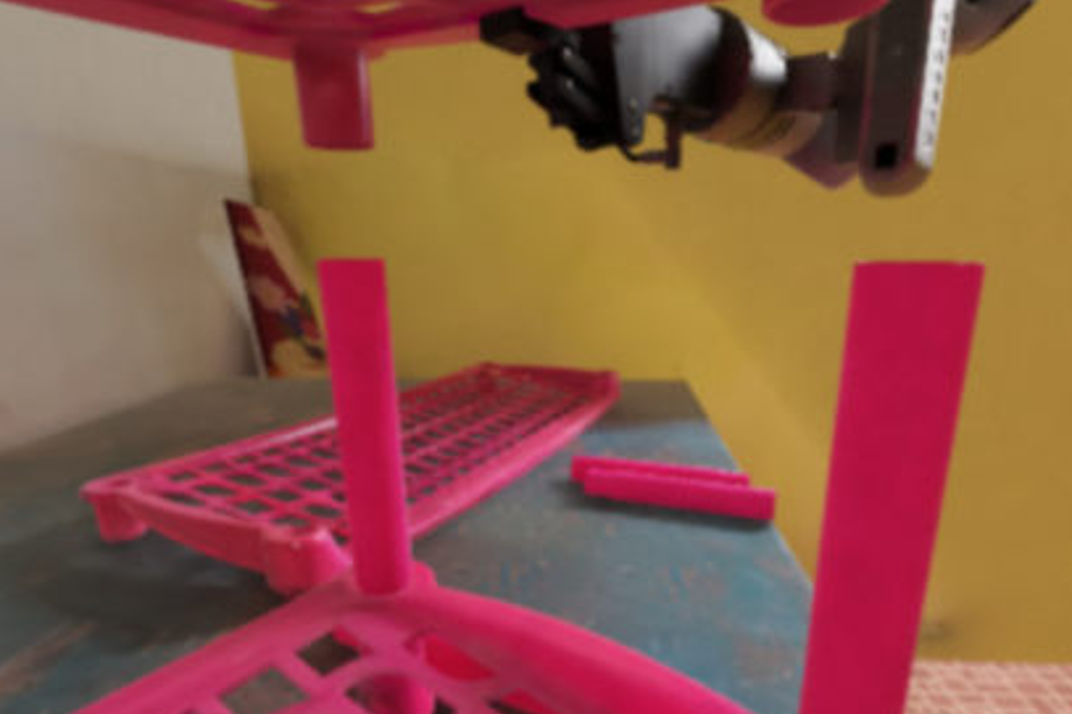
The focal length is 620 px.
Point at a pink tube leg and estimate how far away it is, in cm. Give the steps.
Position in the image: (356, 367)
Opposite edges: (349, 258), (389, 595)
Size in pixels = √((389 − 349)² + (595 − 258)²) = 339 px
Real size ≈ 14.5 cm
Distance = focal length × real size ÷ size in pixels = 620 × 14.5 ÷ 339 = 26.5 cm
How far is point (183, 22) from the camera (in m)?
0.221
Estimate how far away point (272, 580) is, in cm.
40.2
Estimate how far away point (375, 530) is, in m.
0.269
